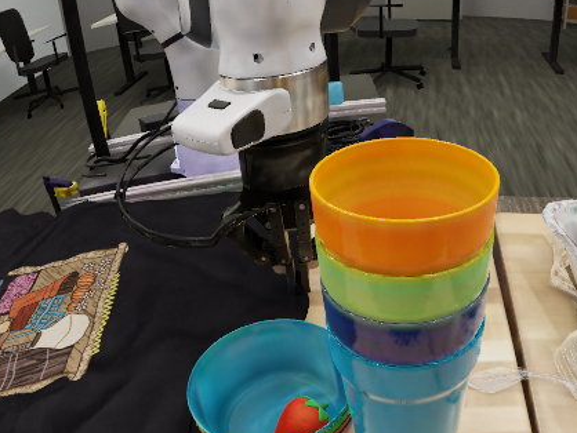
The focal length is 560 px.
<question>Given the orange plastic tumbler at (452, 208) and the point at (359, 304), return the one farther from the camera.</question>
<answer>The orange plastic tumbler at (452, 208) is farther.</answer>
<question>Compare the depth of the point at (372, 404) and the point at (251, 244). Which is farther?</question>
<answer>Looks like the point at (251, 244).</answer>
<question>Depth to the point at (333, 293), please.</question>
<answer>Estimated at 10.4 inches.</answer>
<question>How far away from the viewer does the point at (13, 214) sit?</question>
<answer>Depth: 33.2 inches.</answer>
